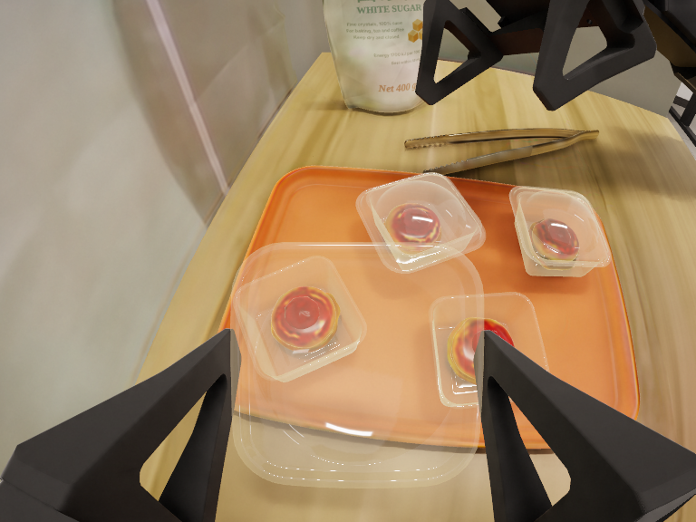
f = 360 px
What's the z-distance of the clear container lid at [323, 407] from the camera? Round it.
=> I'd estimate 4 inches.
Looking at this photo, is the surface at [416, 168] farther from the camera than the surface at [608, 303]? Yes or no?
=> yes
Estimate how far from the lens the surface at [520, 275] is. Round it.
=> Approximately 10 inches.
